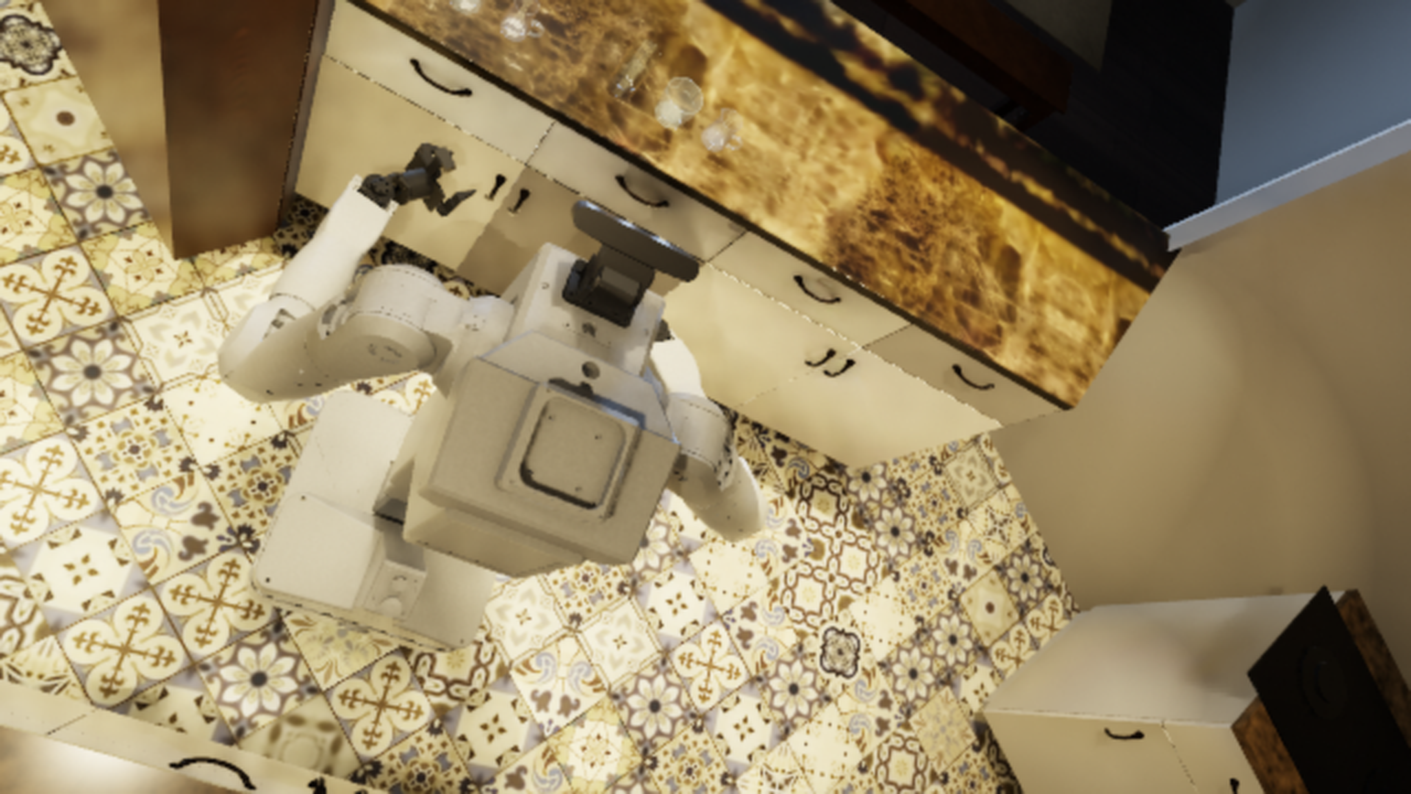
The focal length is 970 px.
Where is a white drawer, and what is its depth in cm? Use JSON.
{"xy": [827, 301], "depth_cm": 216.3}
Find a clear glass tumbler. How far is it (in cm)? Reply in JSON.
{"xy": [682, 109], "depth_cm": 196.3}
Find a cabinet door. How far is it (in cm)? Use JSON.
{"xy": [865, 428], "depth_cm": 277.7}
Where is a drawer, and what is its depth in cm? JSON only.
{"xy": [929, 351], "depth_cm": 227.5}
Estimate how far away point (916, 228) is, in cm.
220.9
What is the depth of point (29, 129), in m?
2.314
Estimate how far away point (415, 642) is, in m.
2.199
